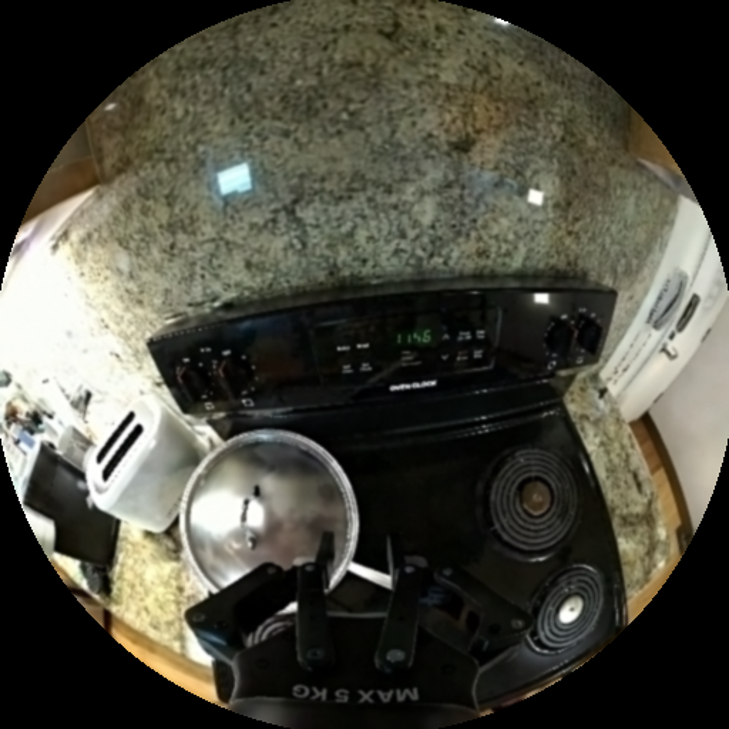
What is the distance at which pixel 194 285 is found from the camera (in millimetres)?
295

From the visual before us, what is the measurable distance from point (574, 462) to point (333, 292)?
21.41 inches

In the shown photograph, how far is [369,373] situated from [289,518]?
24.2 cm

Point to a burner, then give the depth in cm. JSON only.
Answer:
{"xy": [536, 496], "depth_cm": 33.3}

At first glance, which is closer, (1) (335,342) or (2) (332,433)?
(1) (335,342)

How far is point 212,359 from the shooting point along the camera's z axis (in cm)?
29.9

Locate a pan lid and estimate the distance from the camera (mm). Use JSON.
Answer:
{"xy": [232, 517], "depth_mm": 311}

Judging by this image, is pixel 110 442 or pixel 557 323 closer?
pixel 557 323

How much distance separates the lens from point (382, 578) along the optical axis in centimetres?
24.8

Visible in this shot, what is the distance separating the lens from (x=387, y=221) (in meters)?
0.27

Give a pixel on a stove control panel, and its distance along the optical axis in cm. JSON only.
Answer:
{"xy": [393, 363], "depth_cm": 31.8}

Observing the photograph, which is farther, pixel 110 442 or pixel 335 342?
pixel 110 442

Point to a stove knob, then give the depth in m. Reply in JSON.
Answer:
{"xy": [235, 376], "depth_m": 0.298}

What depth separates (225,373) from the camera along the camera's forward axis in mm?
281

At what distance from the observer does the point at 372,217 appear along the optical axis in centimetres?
26.1

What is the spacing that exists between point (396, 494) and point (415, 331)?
0.904 ft

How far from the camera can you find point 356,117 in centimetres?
17.2

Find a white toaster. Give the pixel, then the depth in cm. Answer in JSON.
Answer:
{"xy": [133, 454], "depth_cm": 30.9}

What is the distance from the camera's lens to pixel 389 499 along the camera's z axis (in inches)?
15.23

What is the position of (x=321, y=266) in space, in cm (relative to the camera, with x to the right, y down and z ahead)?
(-5.5, -12.3, 30.4)

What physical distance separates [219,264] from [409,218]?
0.804ft

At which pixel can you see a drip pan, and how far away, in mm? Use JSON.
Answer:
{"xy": [494, 537], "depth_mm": 312}

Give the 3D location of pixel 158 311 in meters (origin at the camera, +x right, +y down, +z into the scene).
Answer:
(-0.331, -0.086, 0.313)
